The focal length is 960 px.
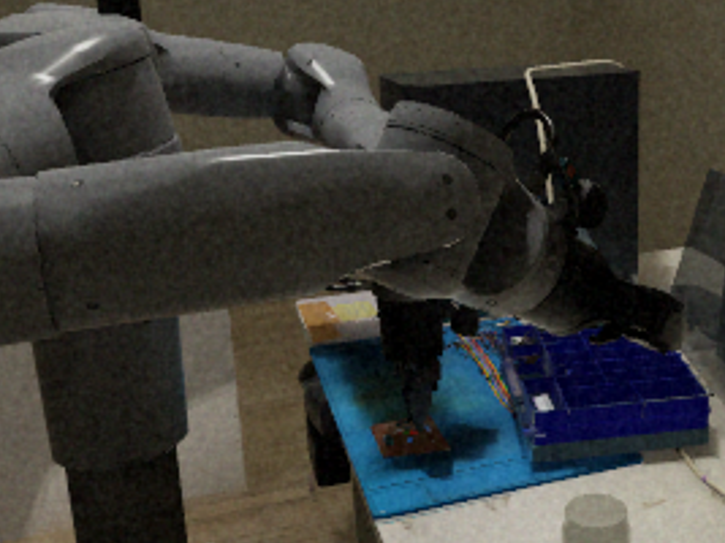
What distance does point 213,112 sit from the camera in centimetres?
119.3

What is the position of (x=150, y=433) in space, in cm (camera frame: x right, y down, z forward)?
(-19.2, 15.0, 99.0)

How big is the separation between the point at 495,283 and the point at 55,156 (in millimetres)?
299

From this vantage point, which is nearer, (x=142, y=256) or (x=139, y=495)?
(x=142, y=256)

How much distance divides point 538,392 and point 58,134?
598mm

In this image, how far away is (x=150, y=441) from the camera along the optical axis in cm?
99.3

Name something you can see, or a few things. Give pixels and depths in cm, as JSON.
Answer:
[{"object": "blue mat", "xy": [348, 392], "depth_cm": 125.3}, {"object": "grey translucent panel", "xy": [658, 414], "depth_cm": 100.2}]

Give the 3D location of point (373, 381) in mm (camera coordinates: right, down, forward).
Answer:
(21, 139, 1276)

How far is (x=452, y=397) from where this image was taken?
1208 millimetres

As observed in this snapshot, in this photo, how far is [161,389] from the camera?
0.98m

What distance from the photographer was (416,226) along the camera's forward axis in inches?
19.76

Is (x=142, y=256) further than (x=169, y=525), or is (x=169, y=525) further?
(x=169, y=525)

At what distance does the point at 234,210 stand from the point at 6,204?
0.10 m

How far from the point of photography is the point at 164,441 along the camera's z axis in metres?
1.00

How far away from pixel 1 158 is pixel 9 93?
63 mm

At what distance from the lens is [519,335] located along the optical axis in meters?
1.24

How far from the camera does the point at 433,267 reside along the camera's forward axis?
0.52 m
